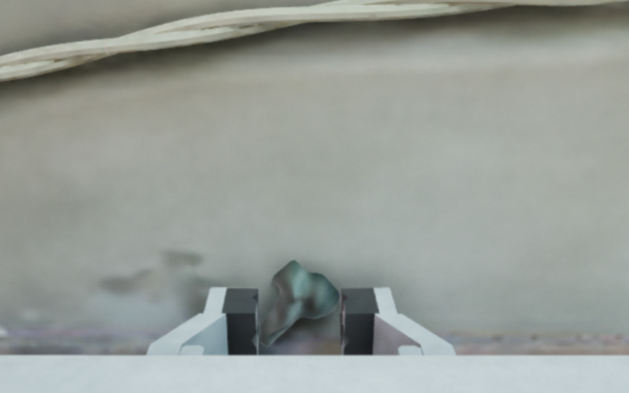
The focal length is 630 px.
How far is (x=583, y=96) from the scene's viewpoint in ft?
0.603

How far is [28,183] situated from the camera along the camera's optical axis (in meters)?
0.189

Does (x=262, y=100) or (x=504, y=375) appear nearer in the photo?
(x=504, y=375)

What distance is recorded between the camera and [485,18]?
175mm

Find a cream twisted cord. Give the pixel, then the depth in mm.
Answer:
(363,6), 167 mm

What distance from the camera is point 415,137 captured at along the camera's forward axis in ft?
0.613

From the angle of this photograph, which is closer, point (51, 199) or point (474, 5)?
point (474, 5)

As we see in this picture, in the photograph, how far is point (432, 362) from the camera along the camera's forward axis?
139 mm

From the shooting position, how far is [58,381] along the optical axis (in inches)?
5.14

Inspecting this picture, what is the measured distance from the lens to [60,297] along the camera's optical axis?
203mm

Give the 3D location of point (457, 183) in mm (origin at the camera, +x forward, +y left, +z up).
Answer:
(192, -43, 4)

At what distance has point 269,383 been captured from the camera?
131 millimetres

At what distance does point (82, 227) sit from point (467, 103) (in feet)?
0.403

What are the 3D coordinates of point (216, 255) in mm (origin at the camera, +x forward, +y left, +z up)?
(199, 31, -19)

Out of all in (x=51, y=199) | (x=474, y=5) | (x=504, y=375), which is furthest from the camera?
(x=51, y=199)

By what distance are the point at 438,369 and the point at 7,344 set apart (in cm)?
14.9

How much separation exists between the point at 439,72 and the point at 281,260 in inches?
2.96

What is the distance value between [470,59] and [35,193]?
13.5cm
